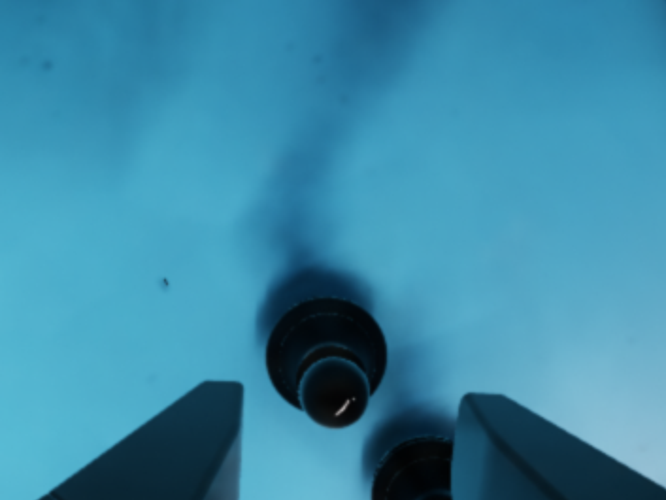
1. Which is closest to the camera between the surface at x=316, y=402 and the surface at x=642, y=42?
The surface at x=316, y=402 is nearer the lens.
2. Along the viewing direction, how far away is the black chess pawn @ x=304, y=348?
137 millimetres or so.
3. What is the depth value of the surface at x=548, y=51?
Maybe 142 millimetres.
